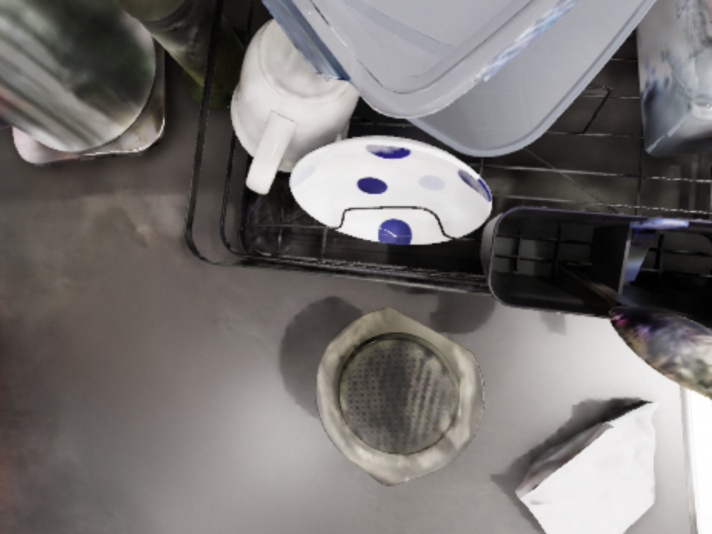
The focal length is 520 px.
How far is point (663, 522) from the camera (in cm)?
39.1
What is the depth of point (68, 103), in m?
0.427
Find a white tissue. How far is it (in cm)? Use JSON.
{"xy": [595, 485], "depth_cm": 38.2}
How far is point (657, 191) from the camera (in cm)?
39.6
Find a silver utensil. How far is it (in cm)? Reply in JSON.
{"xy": [683, 356], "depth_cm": 21.7}
